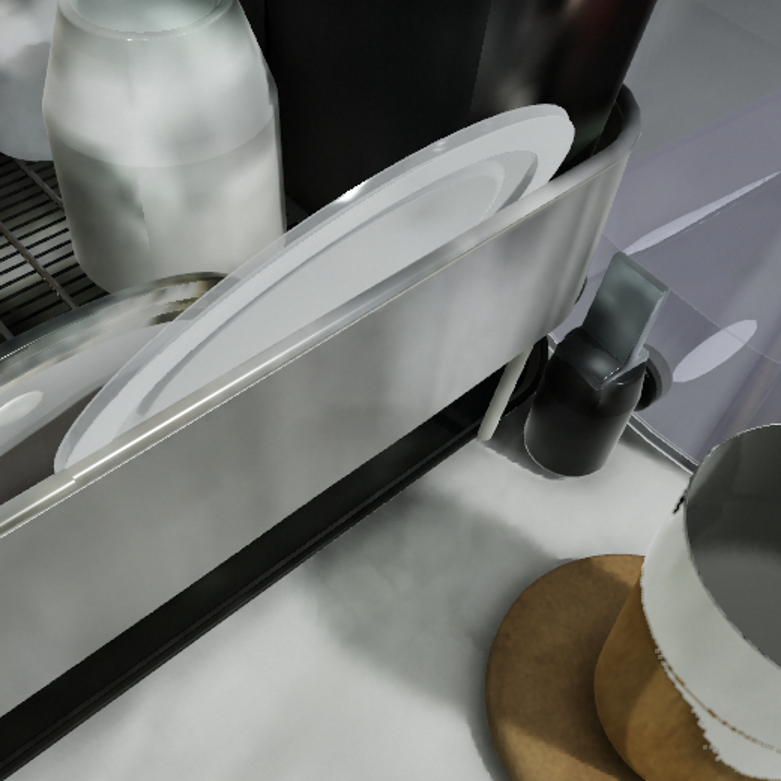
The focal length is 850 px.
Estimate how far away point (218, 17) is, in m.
0.220
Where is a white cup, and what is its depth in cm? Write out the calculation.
Pixel: (155, 156)
Edges: (48, 135), (277, 97)
Size in the image = sqrt((277 - 48)^2 + (135 - 97)^2) = 232 px
True size: about 6.5 cm
Distance = focal length * true size / size in the image = 850 * 6.5 / 232 = 23.8 cm
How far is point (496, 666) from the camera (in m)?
0.261
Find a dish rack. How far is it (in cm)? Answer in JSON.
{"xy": [62, 577], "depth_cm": 17.1}
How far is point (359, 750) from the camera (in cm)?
25.6
